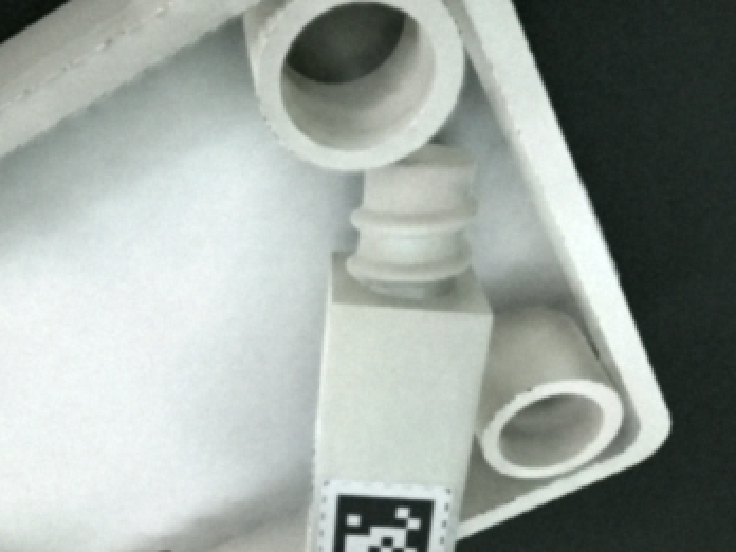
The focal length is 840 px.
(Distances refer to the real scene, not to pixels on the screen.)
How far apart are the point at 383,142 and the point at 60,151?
62 millimetres

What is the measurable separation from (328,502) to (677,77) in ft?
0.370

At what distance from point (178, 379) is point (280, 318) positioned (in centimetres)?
2.9

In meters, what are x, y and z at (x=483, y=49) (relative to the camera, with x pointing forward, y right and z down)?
(0.133, 0.018, -0.035)

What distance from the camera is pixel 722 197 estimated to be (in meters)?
0.202

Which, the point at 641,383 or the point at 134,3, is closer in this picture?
the point at 134,3

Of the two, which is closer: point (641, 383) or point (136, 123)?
point (136, 123)

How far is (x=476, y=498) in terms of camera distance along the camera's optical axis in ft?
0.692

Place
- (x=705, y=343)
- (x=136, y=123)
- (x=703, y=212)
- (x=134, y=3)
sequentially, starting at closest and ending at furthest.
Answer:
(x=134, y=3), (x=136, y=123), (x=703, y=212), (x=705, y=343)

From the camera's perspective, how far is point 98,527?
222 mm

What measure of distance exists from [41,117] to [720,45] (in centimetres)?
13.3

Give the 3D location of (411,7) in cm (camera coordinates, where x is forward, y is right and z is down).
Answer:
(12.6, 0.6, -3.9)

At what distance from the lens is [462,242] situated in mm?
162

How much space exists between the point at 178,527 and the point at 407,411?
0.099 m

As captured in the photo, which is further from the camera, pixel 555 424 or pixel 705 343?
pixel 705 343

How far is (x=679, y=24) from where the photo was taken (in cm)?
17.2

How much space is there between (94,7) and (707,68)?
12.2cm

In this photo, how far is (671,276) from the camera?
0.702 feet

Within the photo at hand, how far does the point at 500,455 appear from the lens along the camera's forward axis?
0.195 metres

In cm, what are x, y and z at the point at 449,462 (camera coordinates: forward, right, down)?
(16.7, 1.6, 3.7)

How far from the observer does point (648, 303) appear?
218 mm

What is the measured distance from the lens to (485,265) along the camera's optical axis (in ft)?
0.628

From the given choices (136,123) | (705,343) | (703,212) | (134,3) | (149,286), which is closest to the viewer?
(134,3)
